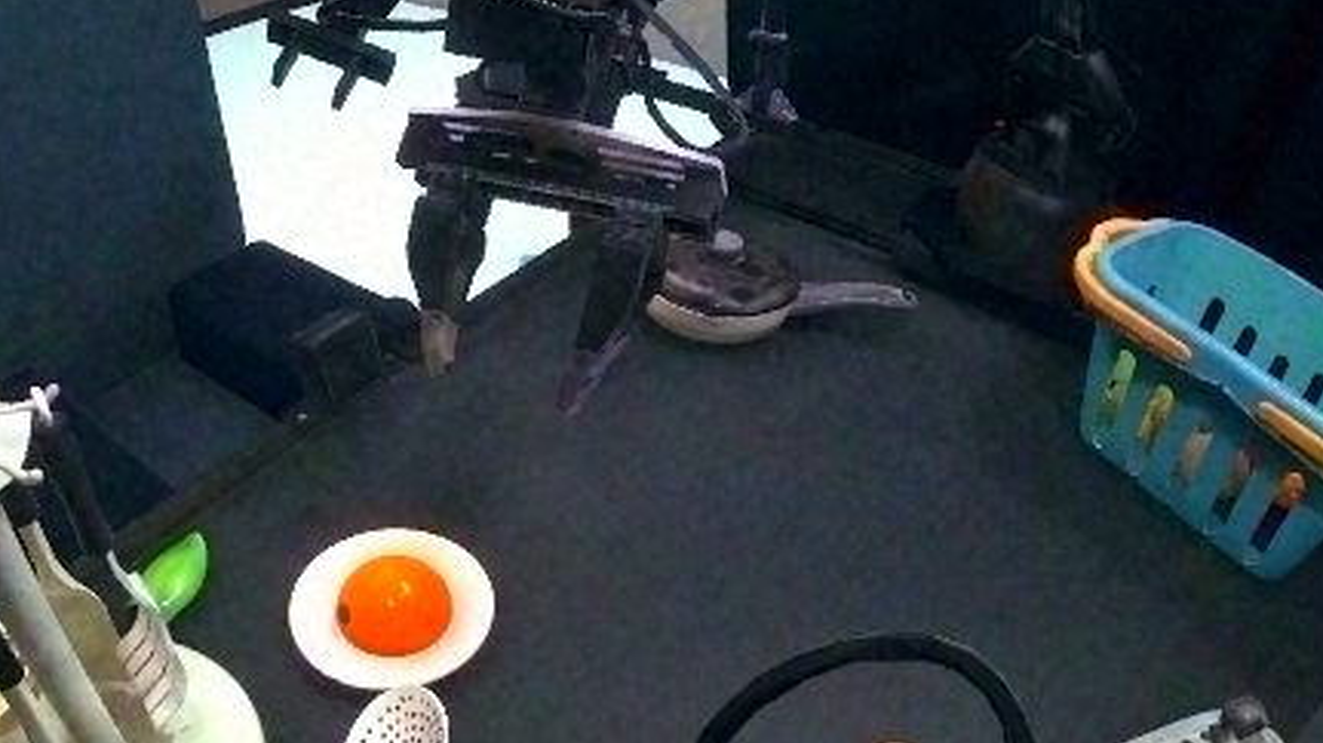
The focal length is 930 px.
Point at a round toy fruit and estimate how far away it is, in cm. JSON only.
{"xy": [372, 597], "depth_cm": 41.5}
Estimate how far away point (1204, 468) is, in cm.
46.9
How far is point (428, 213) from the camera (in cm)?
40.4
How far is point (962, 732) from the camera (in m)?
0.393
